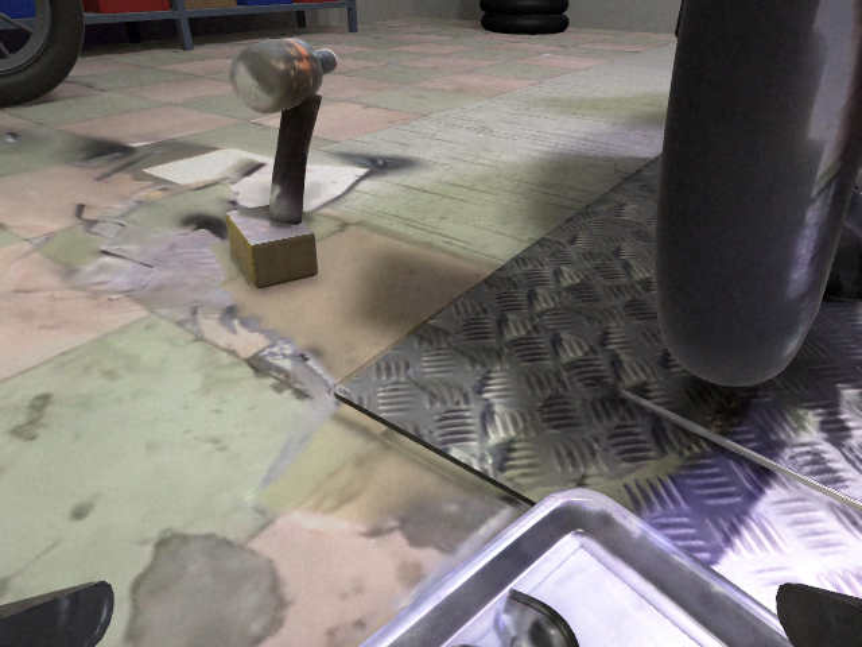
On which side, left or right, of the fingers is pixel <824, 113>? Right.
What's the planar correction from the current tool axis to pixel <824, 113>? Right by 15.0 cm, up by 13.0 cm.
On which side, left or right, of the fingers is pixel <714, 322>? Right.
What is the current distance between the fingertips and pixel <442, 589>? 23.6 cm.
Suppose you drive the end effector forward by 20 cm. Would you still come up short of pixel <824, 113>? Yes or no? No.
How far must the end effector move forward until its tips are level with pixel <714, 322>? 19.7 cm.
